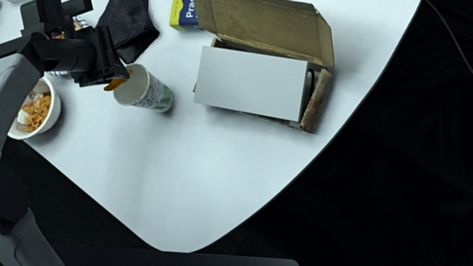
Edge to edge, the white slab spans 0.1 m.
